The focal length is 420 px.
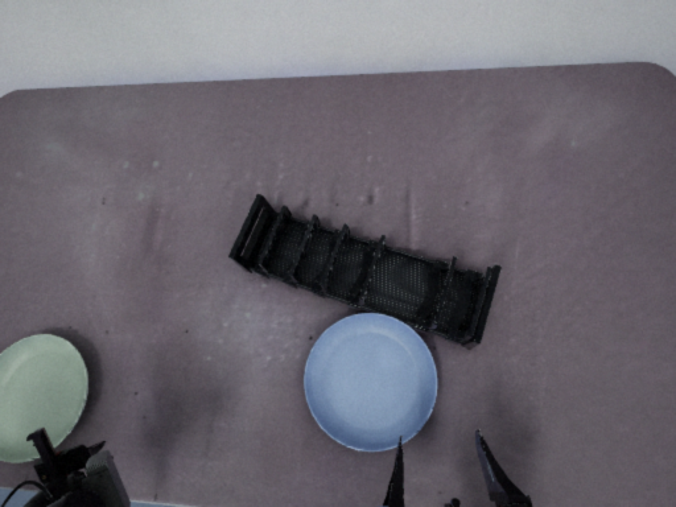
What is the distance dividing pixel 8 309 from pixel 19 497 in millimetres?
1048

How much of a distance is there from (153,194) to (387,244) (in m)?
0.457

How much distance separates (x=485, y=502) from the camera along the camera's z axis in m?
0.583

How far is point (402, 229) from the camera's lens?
727 mm

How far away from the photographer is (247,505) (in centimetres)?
61.9

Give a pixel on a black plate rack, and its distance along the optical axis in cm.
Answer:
(445,305), 66.7 cm

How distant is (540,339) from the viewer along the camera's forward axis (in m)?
0.641

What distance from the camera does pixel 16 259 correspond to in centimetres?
80.5

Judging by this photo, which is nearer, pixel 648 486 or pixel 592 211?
pixel 648 486

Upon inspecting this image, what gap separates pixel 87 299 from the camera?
29.89 inches

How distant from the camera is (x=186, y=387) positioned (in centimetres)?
68.6

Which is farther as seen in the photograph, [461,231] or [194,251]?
[194,251]

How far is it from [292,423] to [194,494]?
0.176m

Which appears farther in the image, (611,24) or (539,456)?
(611,24)

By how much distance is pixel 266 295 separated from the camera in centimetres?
71.9

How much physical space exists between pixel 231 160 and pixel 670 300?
0.767 metres

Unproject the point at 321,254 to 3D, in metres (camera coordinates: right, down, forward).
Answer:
(-0.028, 0.001, 0.720)

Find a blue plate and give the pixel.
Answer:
(394, 390)

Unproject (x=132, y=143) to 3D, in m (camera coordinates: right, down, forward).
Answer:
(-0.416, -0.223, 0.859)
